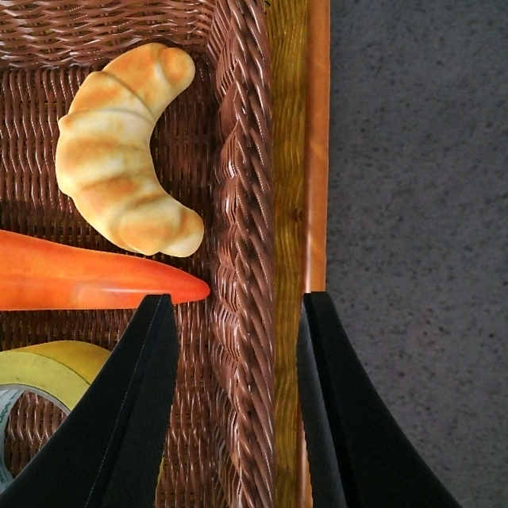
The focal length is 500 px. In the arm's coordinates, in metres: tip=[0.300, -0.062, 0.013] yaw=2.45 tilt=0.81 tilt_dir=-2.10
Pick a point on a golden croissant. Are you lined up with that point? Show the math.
Golden croissant: pixel (105, 127)
Spot straight below the gripper: (286, 297)
Gap right in the picture ~ -0.085 m
Gap up in the picture ~ 0.081 m
Picture right, in the arm's axes = (cos(yaw), sin(yaw)) = (cos(2.45), sin(2.45)) = (-0.770, 0.638)
Picture up, in the arm's axes = (-sin(yaw), cos(yaw)) = (-0.638, -0.770)
Move = gap right * picture right + gap up * picture up = -0.085 * (-0.770, 0.638) + 0.081 * (-0.638, -0.770) = (0.014, -0.117) m
Target = tip + move = (0.300, -0.062) + (0.014, -0.117) = (0.314, -0.179) m
Distance to move = sqrt(0.014**2 + (-0.117)**2) = 0.118 m
Lined up (within 0.02 m)? 0.118 >= 0.02, so no
